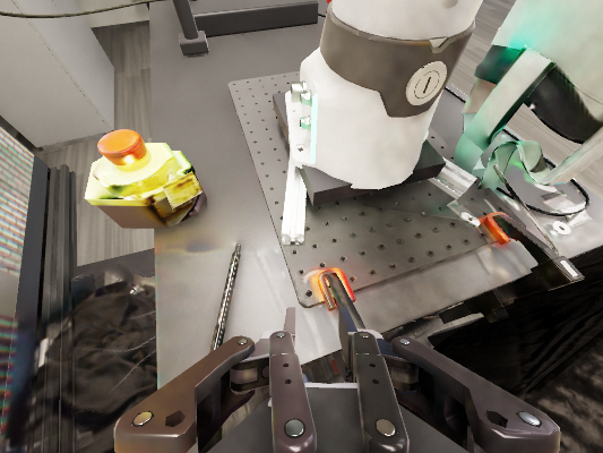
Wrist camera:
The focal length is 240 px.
Prompt: The pen at [231, 278] from the emergency stop button at [121, 184], distance? Report lengths in millimeters. Number only.
Response: 149

Prompt: How far away from the viewer does the point at [334, 131] sit? Report lengths in millimeters. Number only.
Response: 243

Prompt: Any idea how far the point at [243, 152] is from the point at [334, 131]? Report lengths in millimeters. Number only.
Response: 200

Prompt: What depth does the camera see the emergency stop button at [121, 184] at? Report lengths in millimeters. Number only.
Response: 249

Prompt: Which would the camera see as farther away: the pen at [231, 278] or the point at [243, 152]?
Response: point at [243, 152]

Prompt: Which lies at a shorter distance from the camera: the point at [541, 118] or the point at [251, 67]?
Response: point at [541, 118]

Prompt: The point at [17, 65] or the point at [290, 59], which one's closer?
Response: point at [290, 59]

